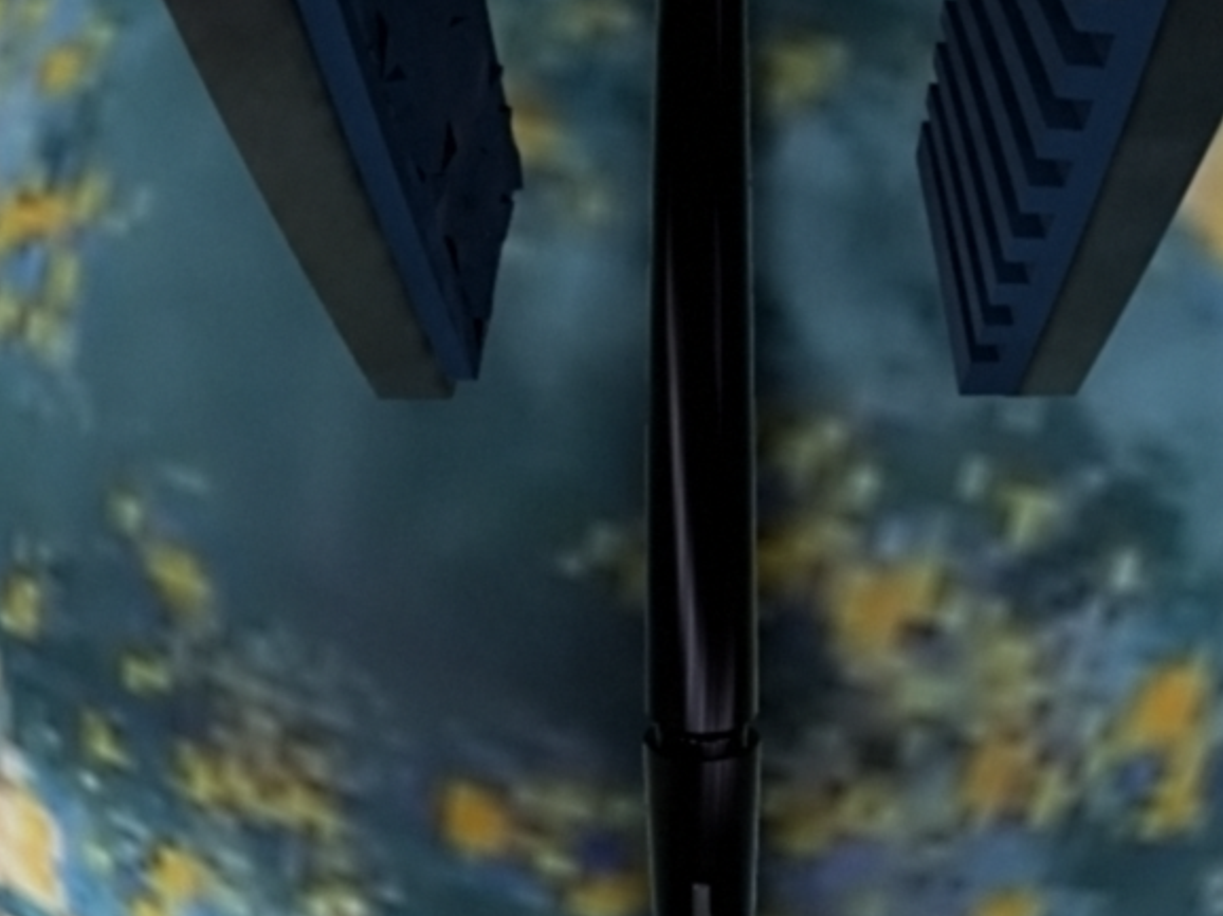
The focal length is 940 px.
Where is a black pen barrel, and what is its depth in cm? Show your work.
Position in the image: (686, 235)
Endpoints: (647, 340), (752, 340)
Size in pixels = 752 - 647 = 105 px
Actual size ~ 1.0 cm
Depth = focal length * actual size / size in pixels = 940 * 1.0 / 105 = 9.0 cm
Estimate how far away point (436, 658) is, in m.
0.100
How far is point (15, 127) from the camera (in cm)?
9.7
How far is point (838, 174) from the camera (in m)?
0.098
